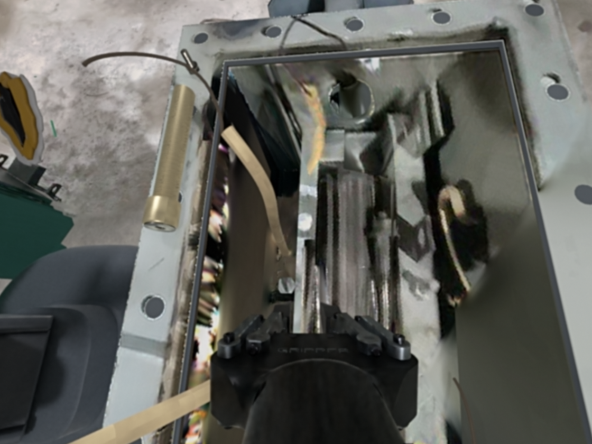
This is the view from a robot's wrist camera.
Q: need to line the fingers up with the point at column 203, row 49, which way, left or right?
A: Left, judging by the image.
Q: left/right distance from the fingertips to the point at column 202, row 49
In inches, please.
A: About 3.7 inches left.
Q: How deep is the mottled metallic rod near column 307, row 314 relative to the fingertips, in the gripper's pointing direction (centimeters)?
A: 0.6 centimeters or so.
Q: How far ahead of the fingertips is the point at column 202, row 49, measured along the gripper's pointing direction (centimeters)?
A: I'd say 0.8 centimeters.
